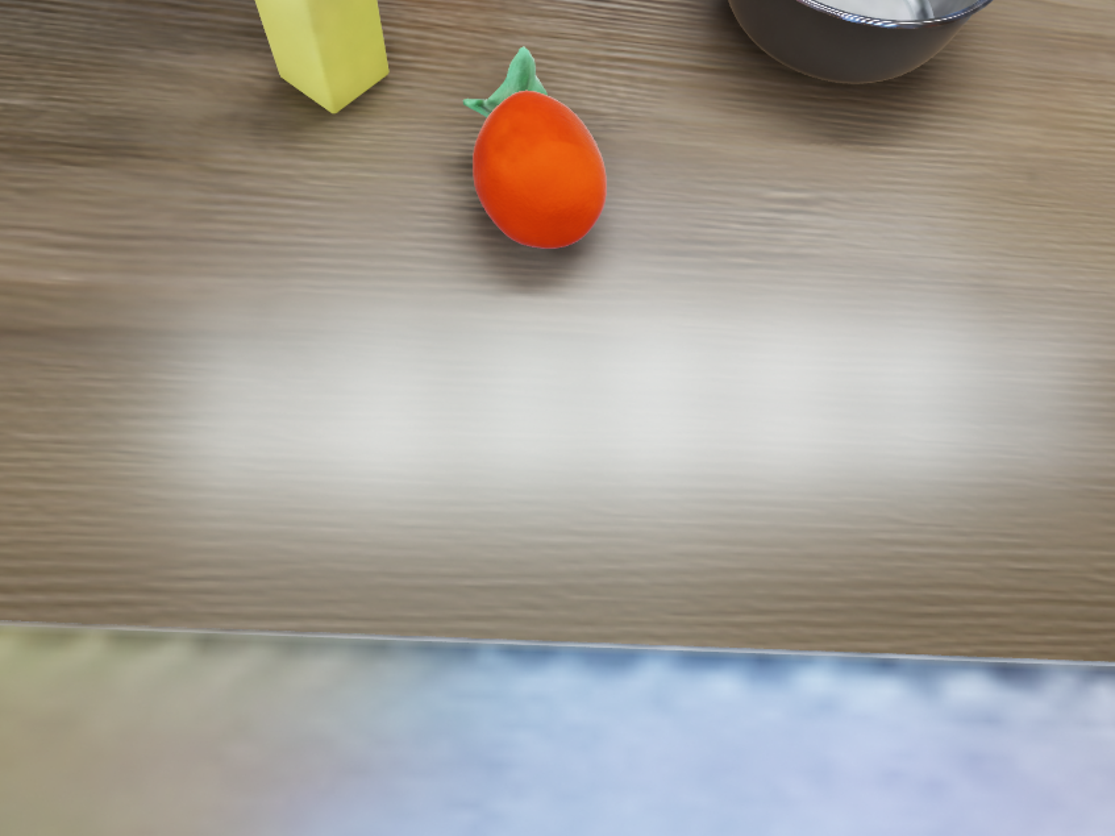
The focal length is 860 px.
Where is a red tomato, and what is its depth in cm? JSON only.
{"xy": [525, 187], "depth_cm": 26.9}
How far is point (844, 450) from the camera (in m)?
0.280
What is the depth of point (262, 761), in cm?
11.0
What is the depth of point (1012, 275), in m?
0.323
